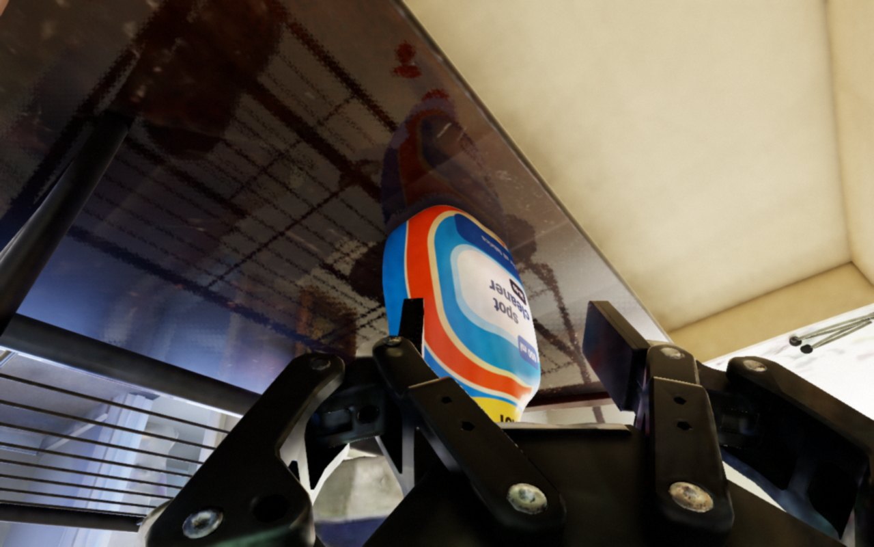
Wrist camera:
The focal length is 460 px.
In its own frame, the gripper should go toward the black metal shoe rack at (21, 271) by 20 cm left and 1 cm up.
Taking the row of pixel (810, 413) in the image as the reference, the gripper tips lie above it.
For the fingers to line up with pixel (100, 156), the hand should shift 20 cm left.
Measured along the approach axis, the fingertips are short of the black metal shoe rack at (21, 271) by 3 cm.
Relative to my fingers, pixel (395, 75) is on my left.
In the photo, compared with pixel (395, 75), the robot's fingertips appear lower.
